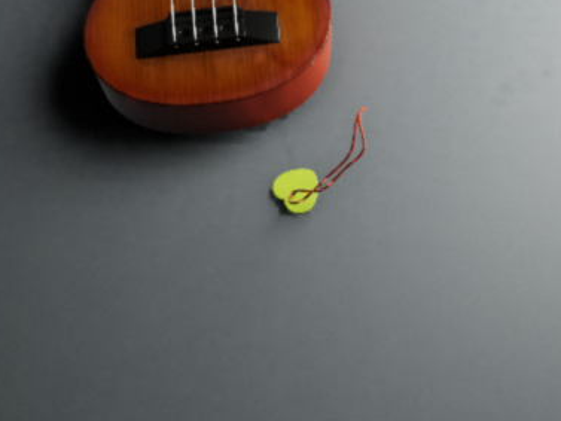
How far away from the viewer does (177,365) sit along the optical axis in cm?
32.3

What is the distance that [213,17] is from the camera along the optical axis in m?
0.340

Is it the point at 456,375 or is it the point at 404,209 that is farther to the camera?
the point at 404,209

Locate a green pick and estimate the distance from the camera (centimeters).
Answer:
(307,201), 34.3 centimeters

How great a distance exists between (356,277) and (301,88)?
0.086 m

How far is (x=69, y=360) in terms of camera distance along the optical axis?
326 millimetres

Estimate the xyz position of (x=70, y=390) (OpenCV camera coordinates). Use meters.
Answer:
(-0.085, 0.072, 0.322)

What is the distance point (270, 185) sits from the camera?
35.0cm

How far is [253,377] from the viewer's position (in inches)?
12.61

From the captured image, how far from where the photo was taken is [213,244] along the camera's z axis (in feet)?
1.119

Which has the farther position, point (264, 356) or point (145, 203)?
point (145, 203)

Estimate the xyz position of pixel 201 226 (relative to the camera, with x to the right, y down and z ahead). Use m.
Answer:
(-0.034, 0.007, 0.344)

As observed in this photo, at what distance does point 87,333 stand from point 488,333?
164 millimetres

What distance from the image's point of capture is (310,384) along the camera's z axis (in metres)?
0.318

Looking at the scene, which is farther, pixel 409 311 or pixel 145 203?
pixel 145 203

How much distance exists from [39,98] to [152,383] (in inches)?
5.76

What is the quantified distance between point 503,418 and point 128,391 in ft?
0.482

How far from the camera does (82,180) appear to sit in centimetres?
35.5

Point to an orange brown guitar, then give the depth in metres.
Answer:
[216,3], 0.349 metres
